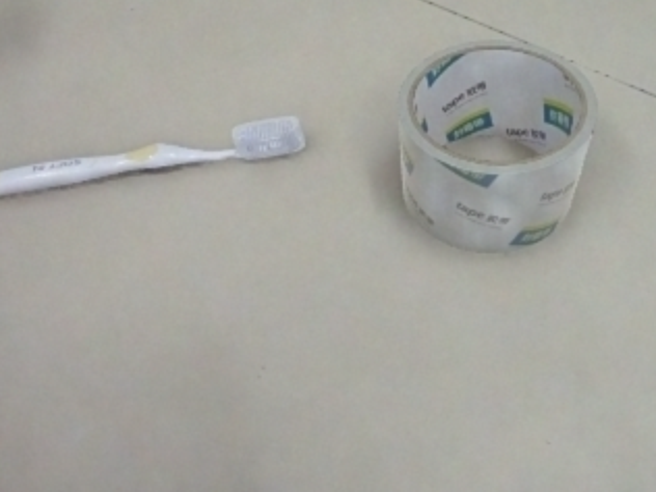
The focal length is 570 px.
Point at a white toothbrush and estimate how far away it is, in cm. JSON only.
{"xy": [275, 142], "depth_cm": 31.0}
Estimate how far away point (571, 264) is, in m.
0.28
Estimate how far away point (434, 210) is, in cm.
27.0
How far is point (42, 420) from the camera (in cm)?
24.5
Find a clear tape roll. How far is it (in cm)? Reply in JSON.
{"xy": [436, 98], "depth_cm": 29.0}
